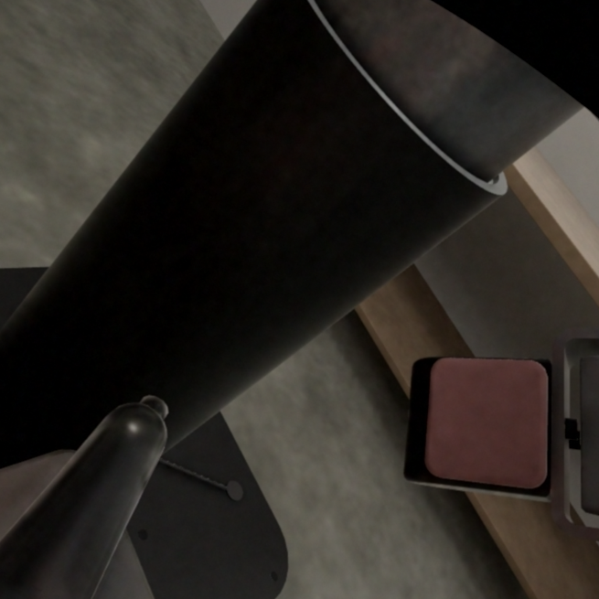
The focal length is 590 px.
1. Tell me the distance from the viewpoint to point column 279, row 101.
Depth: 272 mm.
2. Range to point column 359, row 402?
I'd say 1911 mm.
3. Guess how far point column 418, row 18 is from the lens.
Looks like 245 mm.
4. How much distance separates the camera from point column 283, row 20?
Roughly 270 mm from the viewpoint.
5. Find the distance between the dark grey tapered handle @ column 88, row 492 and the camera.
Close to 175 mm.
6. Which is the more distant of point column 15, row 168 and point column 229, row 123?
Point column 15, row 168 sits farther back.
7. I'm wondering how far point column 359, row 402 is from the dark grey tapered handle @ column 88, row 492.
1776 mm or so.
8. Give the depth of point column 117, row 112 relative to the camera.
That's 1901 mm.
